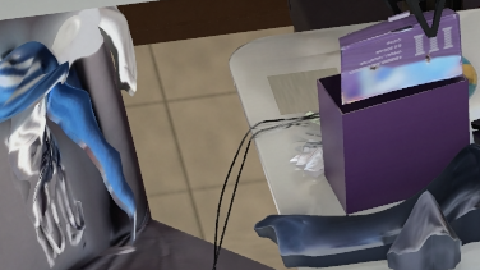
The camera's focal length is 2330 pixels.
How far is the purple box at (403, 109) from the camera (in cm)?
371.2
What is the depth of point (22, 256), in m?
4.073
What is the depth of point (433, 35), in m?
3.598
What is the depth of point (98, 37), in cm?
415.8
